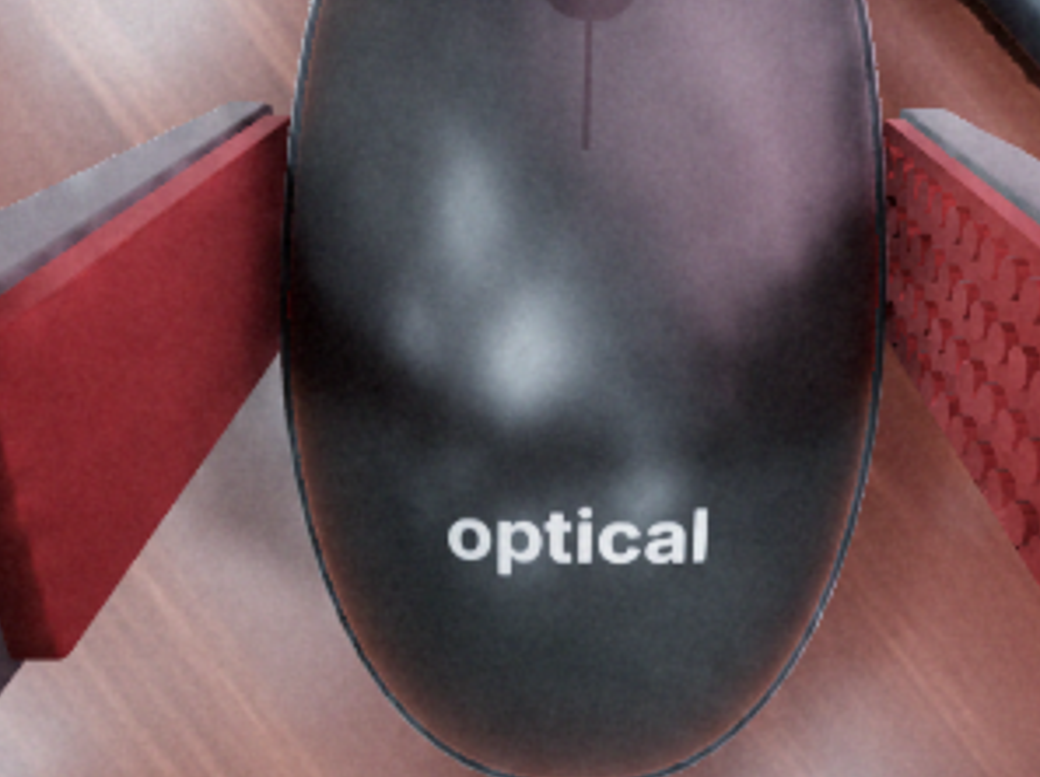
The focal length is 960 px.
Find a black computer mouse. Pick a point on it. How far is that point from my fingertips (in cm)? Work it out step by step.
Where the fingertips would meet: at (587, 199), depth ≈ 10.9 cm
Black computer mouse: at (646, 453), depth ≈ 7.8 cm
Forward = object depth − fingertip depth = 7.8 − 10.9 = -3.1 cm
Right of the fingertips ≈ 0.6 cm
Down from the fingertips ≈ 2.3 cm
Straight-line distance = √(forward² + right² + down²) = √((-3.1)² + 0.6² + 2.3²) = 3.9 cm
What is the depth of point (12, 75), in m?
0.125
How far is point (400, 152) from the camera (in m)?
0.082
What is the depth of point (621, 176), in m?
0.080
